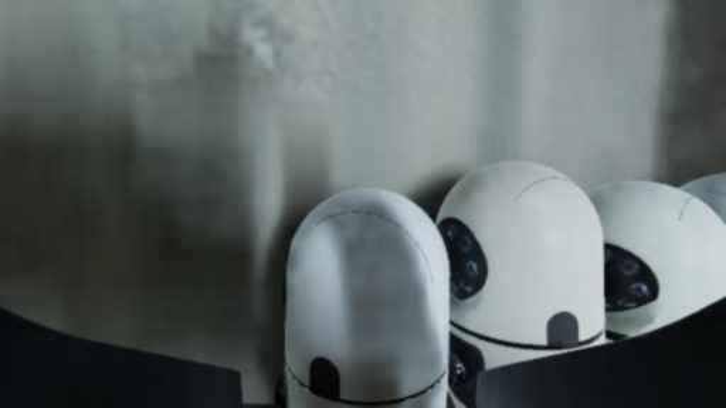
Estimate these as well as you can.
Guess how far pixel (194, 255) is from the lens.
0.150 metres
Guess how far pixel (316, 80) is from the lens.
0.151 metres
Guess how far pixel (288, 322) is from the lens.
0.111 metres
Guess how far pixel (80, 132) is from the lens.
0.136 metres
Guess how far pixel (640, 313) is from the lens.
0.128 metres
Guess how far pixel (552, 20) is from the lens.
0.171 metres
